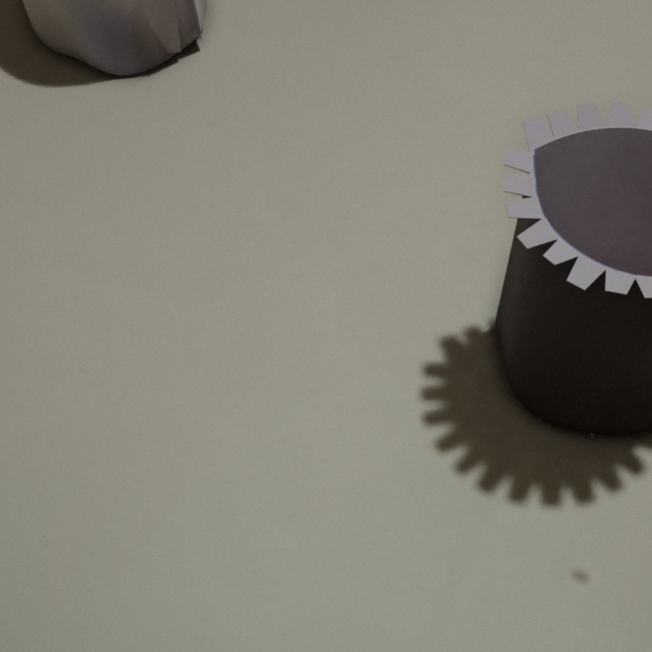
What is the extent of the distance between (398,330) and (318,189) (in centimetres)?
4.9

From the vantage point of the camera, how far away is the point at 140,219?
12.79 inches

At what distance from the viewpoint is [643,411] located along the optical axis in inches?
10.71

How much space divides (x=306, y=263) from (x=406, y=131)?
0.167 feet

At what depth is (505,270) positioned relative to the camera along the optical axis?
0.309 metres

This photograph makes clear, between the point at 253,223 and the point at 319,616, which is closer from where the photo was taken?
the point at 319,616

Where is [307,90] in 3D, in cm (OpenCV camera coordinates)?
(-0.5, -6.4, 35.0)

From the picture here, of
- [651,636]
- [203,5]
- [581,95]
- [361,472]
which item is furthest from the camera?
[203,5]

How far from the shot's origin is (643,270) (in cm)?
29.1

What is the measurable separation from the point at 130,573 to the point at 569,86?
0.176 m

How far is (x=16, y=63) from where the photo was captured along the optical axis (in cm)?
36.2

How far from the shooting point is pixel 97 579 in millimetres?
266

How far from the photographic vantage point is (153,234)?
322 millimetres

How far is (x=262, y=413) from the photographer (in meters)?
0.288

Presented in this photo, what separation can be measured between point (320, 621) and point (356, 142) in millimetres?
133

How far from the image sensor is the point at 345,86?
35.0cm

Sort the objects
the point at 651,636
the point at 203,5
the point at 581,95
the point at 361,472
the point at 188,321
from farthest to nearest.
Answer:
the point at 203,5 → the point at 581,95 → the point at 188,321 → the point at 361,472 → the point at 651,636

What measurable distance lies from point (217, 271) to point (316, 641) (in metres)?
0.099

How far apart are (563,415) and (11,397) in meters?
0.125

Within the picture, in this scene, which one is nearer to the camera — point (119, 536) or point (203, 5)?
point (119, 536)

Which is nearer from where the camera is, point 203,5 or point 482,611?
point 482,611

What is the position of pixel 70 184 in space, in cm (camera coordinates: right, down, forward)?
(-6.6, -3.7, 33.3)

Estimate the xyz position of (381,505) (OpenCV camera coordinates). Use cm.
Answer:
(1.2, 3.8, 27.3)
